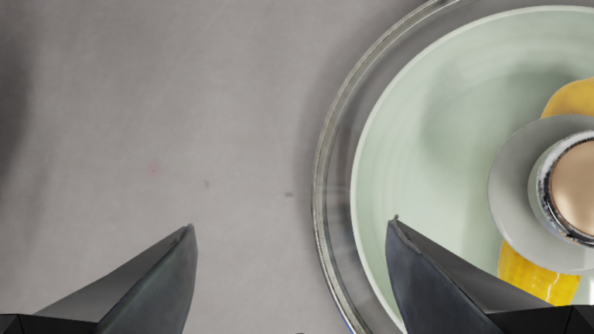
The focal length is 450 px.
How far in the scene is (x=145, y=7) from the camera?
0.30 m

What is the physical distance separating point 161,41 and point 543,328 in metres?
0.28

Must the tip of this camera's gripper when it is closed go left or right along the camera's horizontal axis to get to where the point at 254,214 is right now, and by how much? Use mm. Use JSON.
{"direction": "left", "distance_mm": 24}

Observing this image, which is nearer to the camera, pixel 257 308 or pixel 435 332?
pixel 435 332

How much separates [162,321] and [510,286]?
77 millimetres

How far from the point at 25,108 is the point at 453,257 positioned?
12.04 inches

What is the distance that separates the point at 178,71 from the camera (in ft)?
0.95

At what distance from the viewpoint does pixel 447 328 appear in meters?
0.09

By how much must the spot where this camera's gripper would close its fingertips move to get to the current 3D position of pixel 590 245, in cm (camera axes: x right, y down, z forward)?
(11.0, 0.8, 2.9)

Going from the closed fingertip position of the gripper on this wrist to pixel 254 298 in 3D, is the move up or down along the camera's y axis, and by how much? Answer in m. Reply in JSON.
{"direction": "down", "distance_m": 0.056}

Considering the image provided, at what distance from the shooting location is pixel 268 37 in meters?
0.28

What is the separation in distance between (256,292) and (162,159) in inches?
4.01

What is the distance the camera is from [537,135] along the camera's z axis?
0.20m

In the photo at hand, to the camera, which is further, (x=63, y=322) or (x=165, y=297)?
(x=165, y=297)

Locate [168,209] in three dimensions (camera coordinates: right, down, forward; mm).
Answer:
(-80, 27, 278)

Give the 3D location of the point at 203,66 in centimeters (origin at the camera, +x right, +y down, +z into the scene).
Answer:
(-6.0, -6.4, 28.6)

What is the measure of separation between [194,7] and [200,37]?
2.1cm

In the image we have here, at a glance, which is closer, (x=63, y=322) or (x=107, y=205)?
(x=63, y=322)

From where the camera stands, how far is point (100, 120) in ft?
0.97

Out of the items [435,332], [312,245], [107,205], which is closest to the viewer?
[435,332]

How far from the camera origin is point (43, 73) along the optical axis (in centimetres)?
30.7

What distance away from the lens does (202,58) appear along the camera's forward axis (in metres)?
0.29

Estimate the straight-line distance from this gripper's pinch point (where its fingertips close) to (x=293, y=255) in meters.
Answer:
0.13

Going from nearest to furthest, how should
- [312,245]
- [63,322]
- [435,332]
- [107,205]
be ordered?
[63,322]
[435,332]
[312,245]
[107,205]

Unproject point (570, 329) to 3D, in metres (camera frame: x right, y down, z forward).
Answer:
(0.037, 0.022, 0.060)

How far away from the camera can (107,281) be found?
0.09m

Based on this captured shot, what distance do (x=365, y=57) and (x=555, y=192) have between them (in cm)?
11.5
